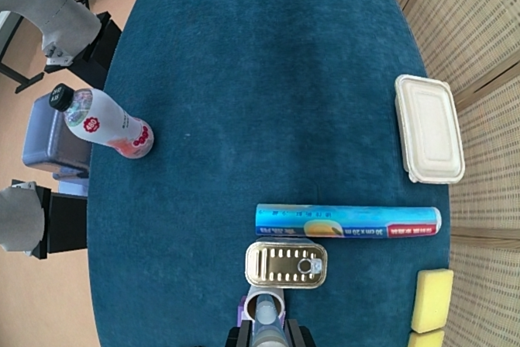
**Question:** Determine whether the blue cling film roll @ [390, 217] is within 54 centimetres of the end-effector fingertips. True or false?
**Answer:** True

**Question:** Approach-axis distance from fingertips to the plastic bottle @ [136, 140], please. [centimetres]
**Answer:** The plastic bottle @ [136, 140] is 18.2 centimetres ahead.

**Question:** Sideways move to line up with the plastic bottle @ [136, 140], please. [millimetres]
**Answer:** Probably 199 millimetres left.

